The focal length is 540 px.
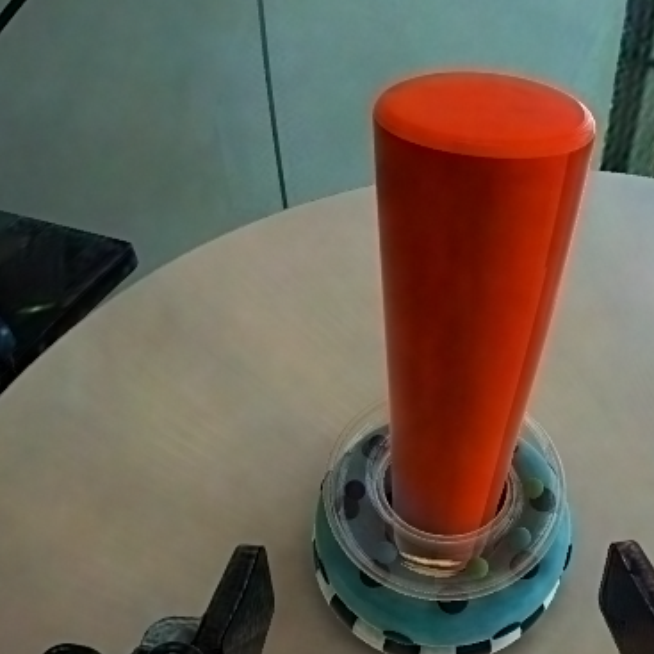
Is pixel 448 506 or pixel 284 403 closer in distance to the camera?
pixel 448 506

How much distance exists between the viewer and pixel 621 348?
291 millimetres

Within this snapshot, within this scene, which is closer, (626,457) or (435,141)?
(435,141)

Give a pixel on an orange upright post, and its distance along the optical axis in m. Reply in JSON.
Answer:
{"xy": [487, 198], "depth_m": 0.079}

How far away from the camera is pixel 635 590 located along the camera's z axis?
0.10 m

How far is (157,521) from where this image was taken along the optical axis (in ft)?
0.80

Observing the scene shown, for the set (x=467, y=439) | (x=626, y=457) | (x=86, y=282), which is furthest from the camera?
(x=86, y=282)

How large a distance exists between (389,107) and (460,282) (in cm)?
3.3

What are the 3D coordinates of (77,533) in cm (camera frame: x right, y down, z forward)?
(-12.9, 10.2, 24.1)

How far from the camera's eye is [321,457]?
10.34 inches

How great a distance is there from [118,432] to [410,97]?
0.844ft

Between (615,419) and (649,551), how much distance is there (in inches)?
3.07

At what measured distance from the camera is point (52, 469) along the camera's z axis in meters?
0.27

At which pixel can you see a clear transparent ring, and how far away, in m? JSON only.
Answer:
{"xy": [451, 580], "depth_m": 0.142}

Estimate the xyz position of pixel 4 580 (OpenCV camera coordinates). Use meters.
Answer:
(-0.169, 0.126, 0.222)

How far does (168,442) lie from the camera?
0.28 metres

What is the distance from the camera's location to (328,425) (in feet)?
0.91

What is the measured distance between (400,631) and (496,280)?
0.419 feet

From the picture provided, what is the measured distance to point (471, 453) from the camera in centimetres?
12.9
